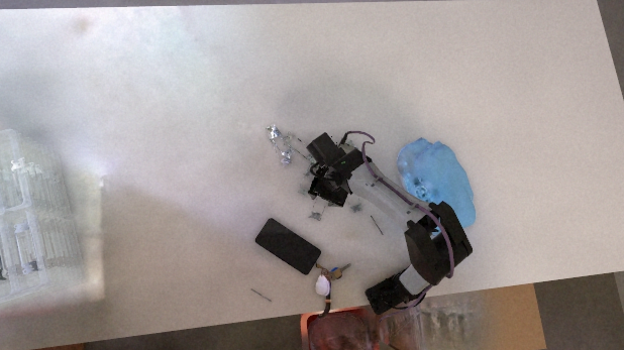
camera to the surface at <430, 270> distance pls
I'd estimate 69.6 cm.
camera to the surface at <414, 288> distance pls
I'd estimate 90.7 cm.
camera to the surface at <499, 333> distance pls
I'd estimate 125.0 cm.
